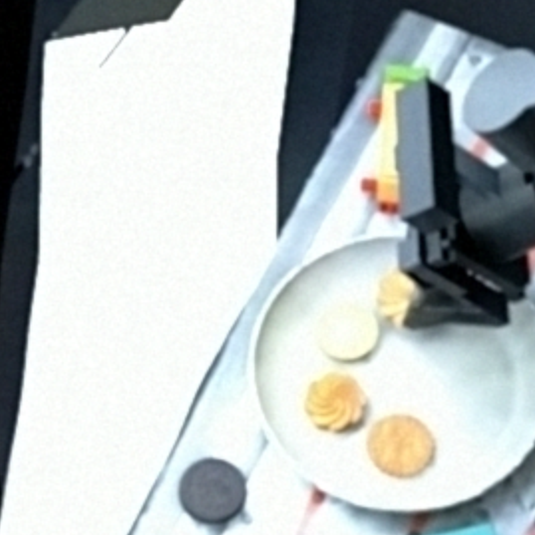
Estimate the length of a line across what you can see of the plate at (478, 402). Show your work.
Physical size ≈ 19.4 cm
Edges: (263, 310), (530, 448)
Apparent size = sqrt((530 - 263)^2 + (448 - 310)^2) = 301 px
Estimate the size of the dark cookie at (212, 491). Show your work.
Physical size ≈ 4.5 cm
Edges: (177, 491), (248, 491)
Apparent size = 248 - 177 = 71 px
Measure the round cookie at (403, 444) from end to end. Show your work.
Physical size ≈ 4.3 cm
Edges: (365, 444), (433, 444)
Apparent size = 433 - 365 = 68 px
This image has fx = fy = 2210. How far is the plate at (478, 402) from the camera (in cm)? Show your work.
Distance from the camera = focal length * physical size / apparent size = 2210 * 19.4 / 301 = 142.4 cm
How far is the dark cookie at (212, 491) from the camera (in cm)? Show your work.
Distance from the camera = focal length * physical size / apparent size = 2210 * 4.5 / 71 = 140.1 cm
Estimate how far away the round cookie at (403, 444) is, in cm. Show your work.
Distance from the camera = focal length * physical size / apparent size = 2210 * 4.3 / 68 = 139.8 cm
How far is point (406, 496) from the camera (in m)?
1.390
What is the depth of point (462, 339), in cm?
145.5
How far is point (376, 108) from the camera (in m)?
1.549
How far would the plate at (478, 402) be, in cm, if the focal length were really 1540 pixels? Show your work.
Distance from the camera = focal length * physical size / apparent size = 1540 * 19.4 / 301 = 99.3 cm
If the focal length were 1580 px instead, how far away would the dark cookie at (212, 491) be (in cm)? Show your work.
Distance from the camera = focal length * physical size / apparent size = 1580 * 4.5 / 71 = 100.1 cm
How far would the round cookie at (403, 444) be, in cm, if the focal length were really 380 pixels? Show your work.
Distance from the camera = focal length * physical size / apparent size = 380 * 4.3 / 68 = 24.0 cm
